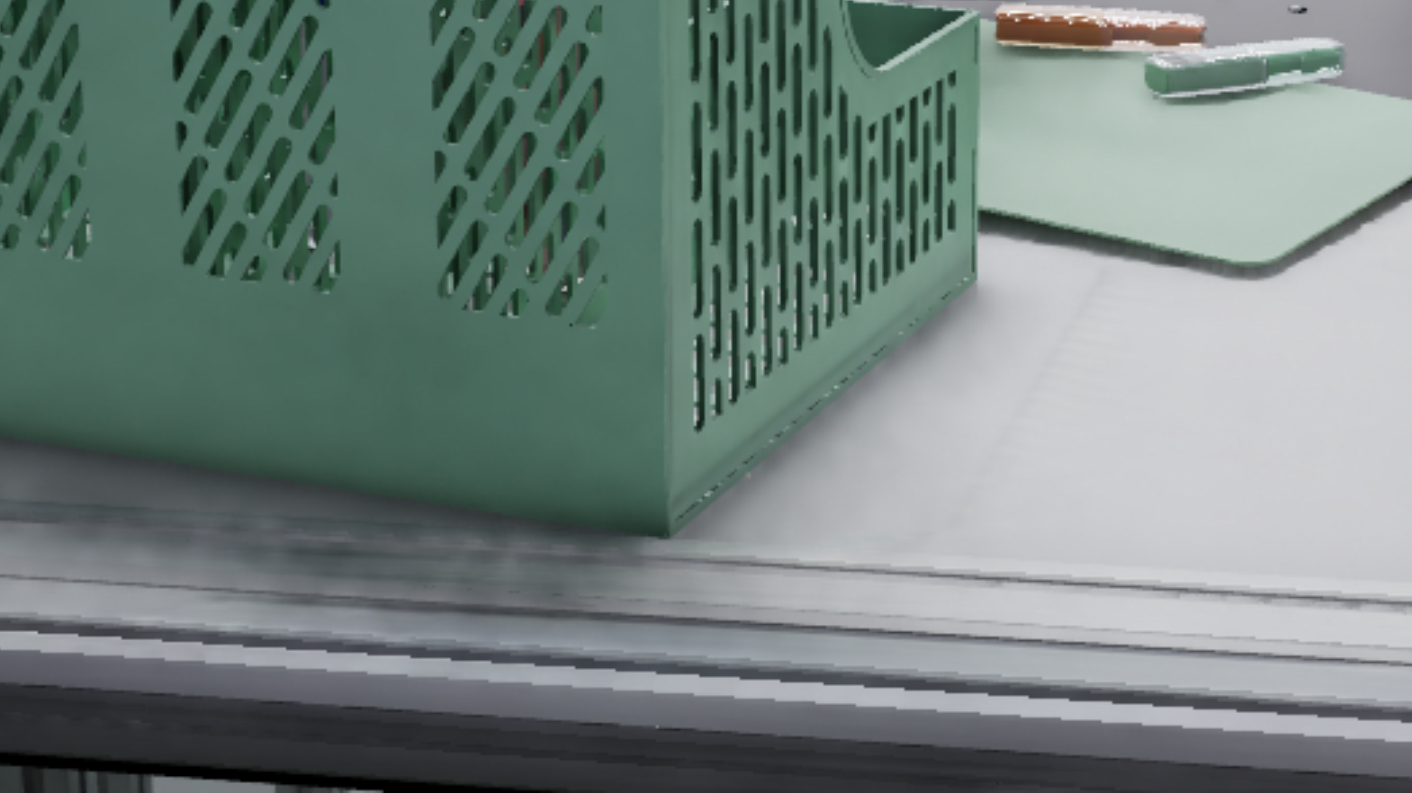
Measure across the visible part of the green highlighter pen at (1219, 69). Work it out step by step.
Real size: about 4.8 cm
Edges: (1145, 78), (1265, 64)
Size in pixels = sqrt((1265 - 1145)^2 + (78 - 64)^2) = 121 px
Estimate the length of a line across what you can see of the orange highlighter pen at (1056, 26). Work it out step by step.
Real size: about 4.3 cm
Edges: (996, 26), (1101, 26)
Size in pixels = 1101 - 996 = 105 px
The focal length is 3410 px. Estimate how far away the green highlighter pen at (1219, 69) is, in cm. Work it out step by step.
Depth = focal length * real size / size in pixels = 3410 * 4.8 / 121 = 135.3 cm
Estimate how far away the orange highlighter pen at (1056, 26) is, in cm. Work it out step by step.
Depth = focal length * real size / size in pixels = 3410 * 4.3 / 105 = 139.6 cm
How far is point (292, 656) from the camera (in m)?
0.845
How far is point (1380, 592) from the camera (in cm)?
87.1
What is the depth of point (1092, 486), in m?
0.952
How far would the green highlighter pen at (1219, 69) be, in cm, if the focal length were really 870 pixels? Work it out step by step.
Depth = focal length * real size / size in pixels = 870 * 4.8 / 121 = 34.5 cm
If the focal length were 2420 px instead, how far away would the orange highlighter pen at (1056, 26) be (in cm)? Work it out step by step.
Depth = focal length * real size / size in pixels = 2420 * 4.3 / 105 = 99.1 cm
